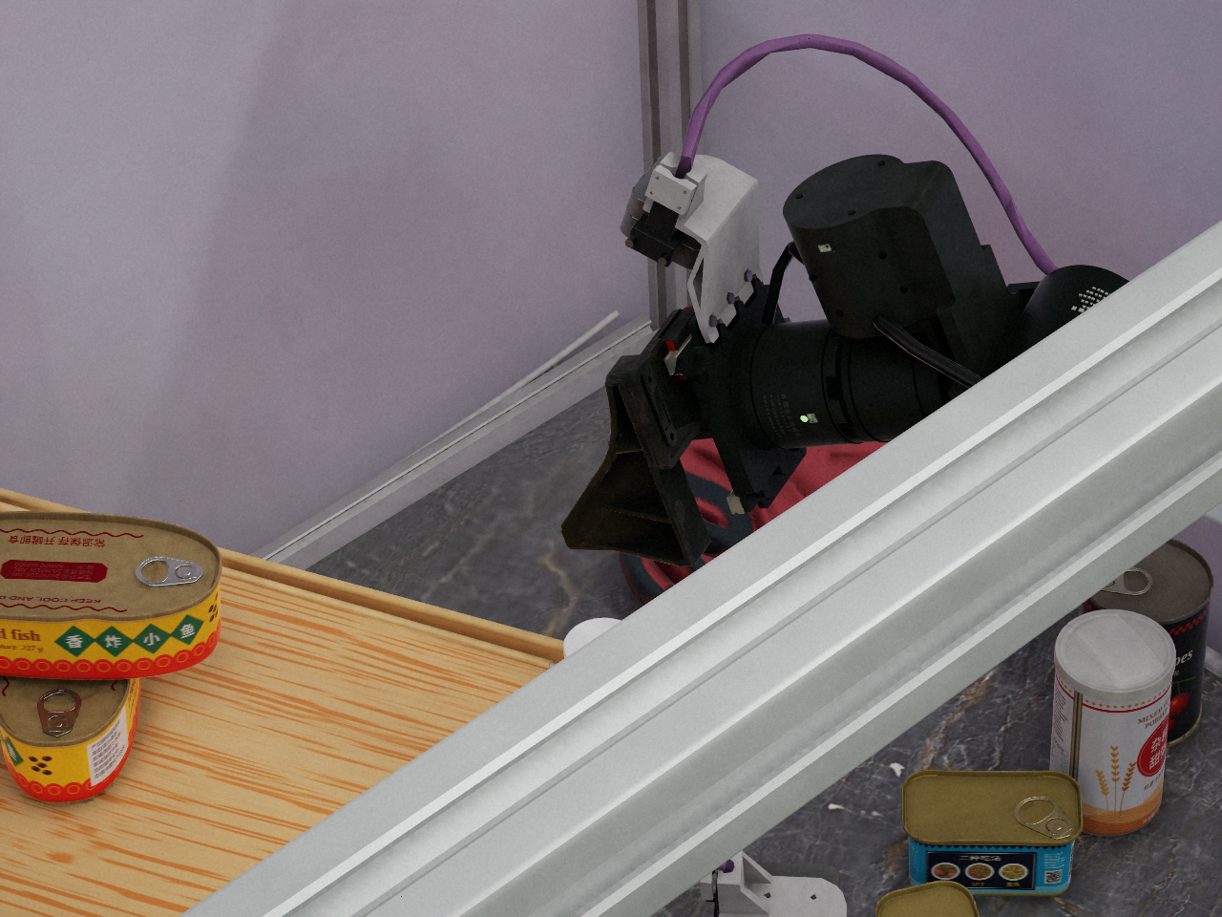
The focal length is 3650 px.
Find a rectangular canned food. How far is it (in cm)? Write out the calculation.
Pixel: (1029, 825)
Edges: (905, 832), (1080, 833)
Apparent span = √((1080 - 905)² + (833 - 832)²) = 175 px
True span ≈ 9.6 cm
Distance from the camera = focal length × true span / apparent span = 3650 × 9.6 / 175 = 200.2 cm
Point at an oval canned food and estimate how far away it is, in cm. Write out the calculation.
Pixel: (71, 605)
Edges: (111, 513), (111, 679)
Apparent span = 679 - 513 = 166 px
True span ≈ 8.1 cm
Distance from the camera = focal length × true span / apparent span = 3650 × 8.1 / 166 = 178.1 cm
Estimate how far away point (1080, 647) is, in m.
2.010
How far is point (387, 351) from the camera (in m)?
2.300
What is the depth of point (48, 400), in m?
2.107
